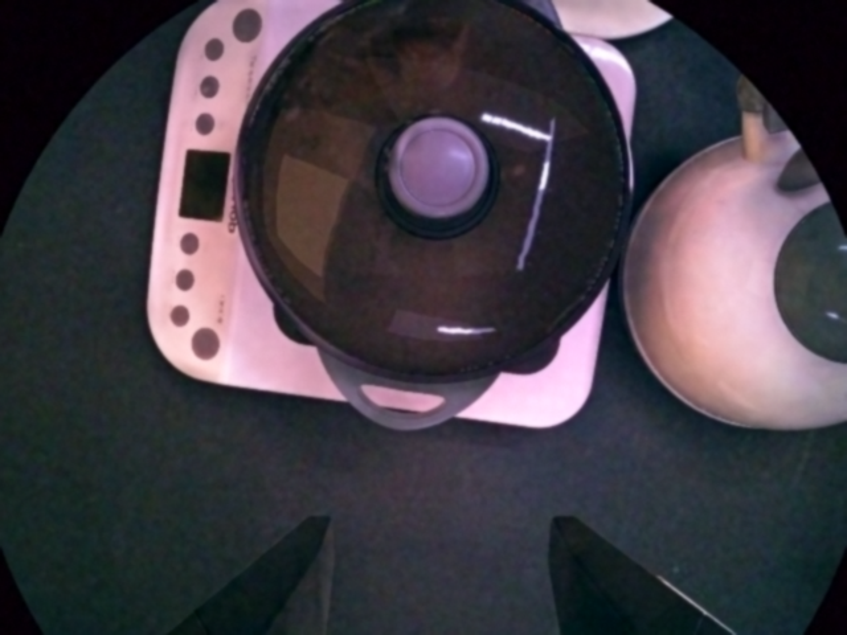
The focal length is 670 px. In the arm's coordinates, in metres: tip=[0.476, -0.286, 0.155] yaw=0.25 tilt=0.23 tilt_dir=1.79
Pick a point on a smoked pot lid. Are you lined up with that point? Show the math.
Smoked pot lid: at (412, 221)
Going straight down, the gripper lands at: (429, 401)
Offset right in the picture: about -0.006 m
Offset up in the picture: about 0.064 m
Picture right, in the arm's axes = (cos(yaw), sin(yaw)) = (cos(0.25), sin(0.25)) = (0.969, 0.247)
Picture up, in the arm's axes = (-sin(yaw), cos(yaw)) = (-0.247, 0.969)
Move = offset right * picture right + offset up * picture up = -0.006 * (0.969, 0.247) + 0.064 * (-0.247, 0.969) = (-0.022, 0.061) m
New position = tip + move = (0.476, -0.286) + (-0.022, 0.061) = (0.454, -0.225) m
Length of the move = sqrt((-0.022)^2 + 0.061^2) = 0.065 m
Lined up (within 0.02 m)? 0.065 >= 0.02, so no
